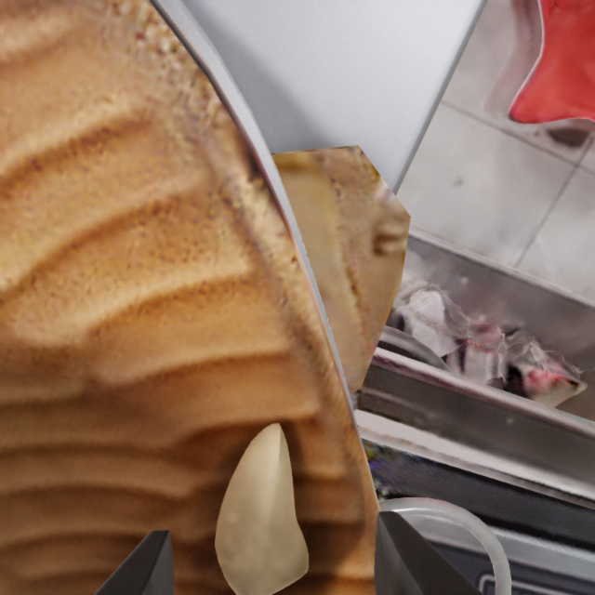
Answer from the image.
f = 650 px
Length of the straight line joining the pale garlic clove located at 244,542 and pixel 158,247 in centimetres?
4.6 centimetres
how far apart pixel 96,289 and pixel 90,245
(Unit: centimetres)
0.7 centimetres
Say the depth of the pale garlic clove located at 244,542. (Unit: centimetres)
9.8 centimetres
